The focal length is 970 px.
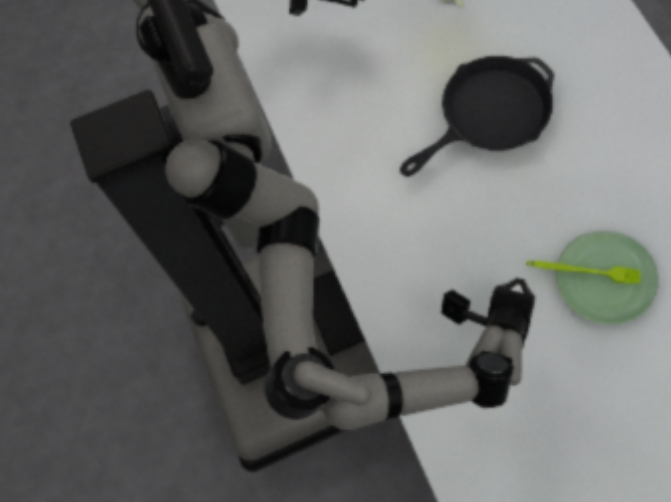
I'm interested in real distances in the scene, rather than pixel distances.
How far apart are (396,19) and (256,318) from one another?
702 millimetres

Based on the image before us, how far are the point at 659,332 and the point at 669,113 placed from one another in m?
0.453

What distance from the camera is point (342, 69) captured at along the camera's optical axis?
1.999 m

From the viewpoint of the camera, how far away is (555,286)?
5.769 feet

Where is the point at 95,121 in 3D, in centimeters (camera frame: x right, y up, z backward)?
(-35.1, 19.0, -143.5)

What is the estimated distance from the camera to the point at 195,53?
1233 millimetres

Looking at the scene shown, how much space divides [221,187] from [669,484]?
0.898 m

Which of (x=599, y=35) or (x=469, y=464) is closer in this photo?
(x=469, y=464)

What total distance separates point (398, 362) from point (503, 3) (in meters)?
0.810

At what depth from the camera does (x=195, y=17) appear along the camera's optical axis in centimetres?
148.7

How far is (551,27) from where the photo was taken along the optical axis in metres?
1.975

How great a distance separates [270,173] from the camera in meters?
1.385

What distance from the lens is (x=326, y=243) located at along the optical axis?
1.850m

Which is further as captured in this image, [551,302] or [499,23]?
[499,23]

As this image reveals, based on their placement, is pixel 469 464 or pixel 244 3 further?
pixel 244 3

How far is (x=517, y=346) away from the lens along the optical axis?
1485 mm

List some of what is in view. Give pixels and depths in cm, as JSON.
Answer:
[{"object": "green plate", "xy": [585, 294], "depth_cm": 174.1}, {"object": "black cast iron frying pan", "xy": [513, 115], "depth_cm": 190.1}]

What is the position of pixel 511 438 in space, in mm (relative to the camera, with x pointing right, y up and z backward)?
(300, -321, -1665)
